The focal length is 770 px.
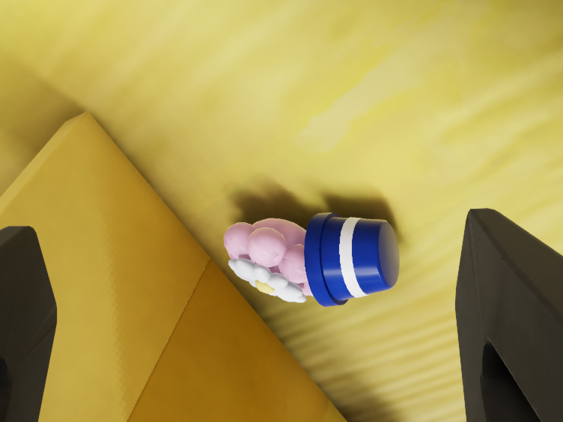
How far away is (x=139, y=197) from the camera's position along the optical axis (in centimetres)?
20.3

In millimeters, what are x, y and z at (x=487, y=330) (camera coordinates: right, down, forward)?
(20, 11, 72)

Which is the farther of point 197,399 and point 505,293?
point 197,399

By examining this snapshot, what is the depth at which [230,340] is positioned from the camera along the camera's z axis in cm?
21.7

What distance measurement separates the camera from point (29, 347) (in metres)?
0.086

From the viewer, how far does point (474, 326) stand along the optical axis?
0.079m

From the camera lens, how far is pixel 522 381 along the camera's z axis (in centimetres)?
6.2

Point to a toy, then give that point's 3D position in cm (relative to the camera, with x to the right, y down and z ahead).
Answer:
[367,254], at (2.0, 1.0, 17.6)

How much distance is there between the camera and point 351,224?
7.13 inches

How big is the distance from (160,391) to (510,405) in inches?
5.16

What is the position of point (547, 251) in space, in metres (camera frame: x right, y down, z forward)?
(0.023, 0.004, 0.067)

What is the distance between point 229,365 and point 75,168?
0.069m

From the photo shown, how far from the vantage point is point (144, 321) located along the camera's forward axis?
19.3 cm

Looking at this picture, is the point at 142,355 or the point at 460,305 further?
the point at 142,355

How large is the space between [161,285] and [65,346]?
0.114 ft

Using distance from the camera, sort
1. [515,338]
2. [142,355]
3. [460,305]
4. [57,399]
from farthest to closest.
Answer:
[142,355] → [57,399] → [460,305] → [515,338]

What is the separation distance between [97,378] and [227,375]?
0.148 feet

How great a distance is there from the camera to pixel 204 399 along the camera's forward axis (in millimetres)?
203
